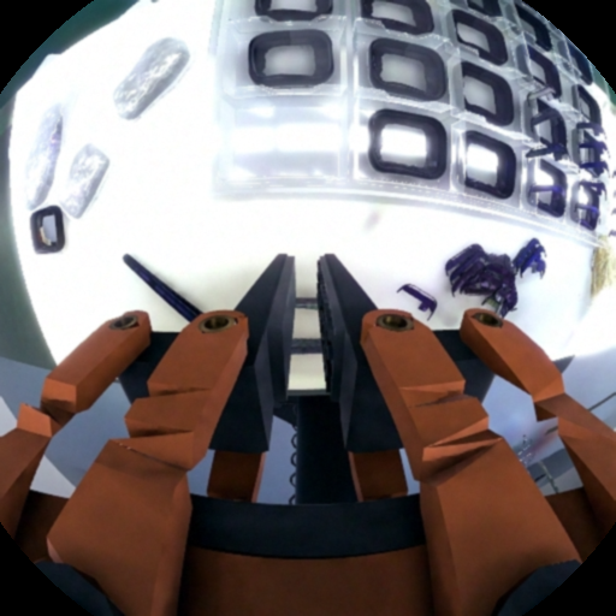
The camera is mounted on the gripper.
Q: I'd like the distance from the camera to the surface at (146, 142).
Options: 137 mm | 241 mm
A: 137 mm
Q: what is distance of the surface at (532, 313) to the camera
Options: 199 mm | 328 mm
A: 199 mm
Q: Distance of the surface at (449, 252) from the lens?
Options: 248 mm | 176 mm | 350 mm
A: 176 mm
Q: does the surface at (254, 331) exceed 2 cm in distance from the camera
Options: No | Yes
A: Yes
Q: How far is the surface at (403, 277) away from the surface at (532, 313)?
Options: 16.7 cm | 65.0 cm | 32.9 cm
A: 16.7 cm
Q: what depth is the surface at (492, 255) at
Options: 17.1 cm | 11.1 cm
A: 17.1 cm
